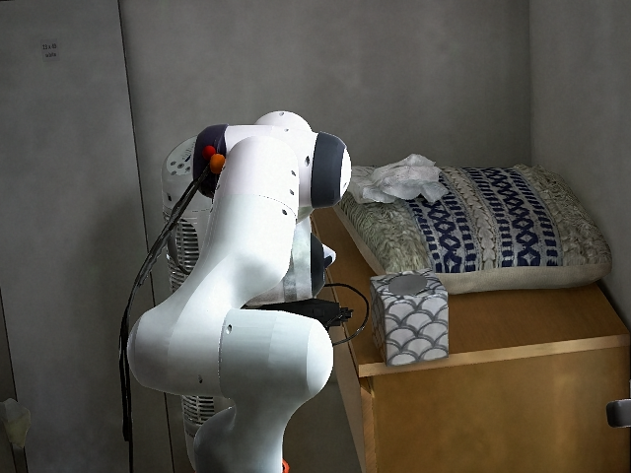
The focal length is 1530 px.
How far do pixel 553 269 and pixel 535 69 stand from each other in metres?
0.645

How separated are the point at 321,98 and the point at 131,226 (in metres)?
0.505

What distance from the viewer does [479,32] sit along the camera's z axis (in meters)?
3.317

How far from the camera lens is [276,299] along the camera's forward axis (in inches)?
95.45

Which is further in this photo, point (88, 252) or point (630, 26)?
point (88, 252)

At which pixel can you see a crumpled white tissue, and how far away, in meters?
(361, 185), 2.879 meters

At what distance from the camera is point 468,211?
2885mm

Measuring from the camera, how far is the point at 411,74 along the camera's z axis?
334.5 cm

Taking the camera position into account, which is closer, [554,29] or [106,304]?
[554,29]

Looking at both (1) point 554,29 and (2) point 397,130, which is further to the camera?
(2) point 397,130

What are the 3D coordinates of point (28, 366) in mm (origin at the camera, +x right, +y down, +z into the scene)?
(-649, 293, 3458)

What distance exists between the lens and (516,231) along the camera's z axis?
2832 mm

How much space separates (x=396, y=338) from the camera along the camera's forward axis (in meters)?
2.595

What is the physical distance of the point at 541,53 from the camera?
322.3 centimetres

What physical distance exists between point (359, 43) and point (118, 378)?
0.936 metres

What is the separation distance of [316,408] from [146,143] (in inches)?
27.39

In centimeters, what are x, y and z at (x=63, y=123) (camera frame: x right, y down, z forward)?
(-54.2, -24.3, 328.9)

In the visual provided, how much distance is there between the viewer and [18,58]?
3.238m
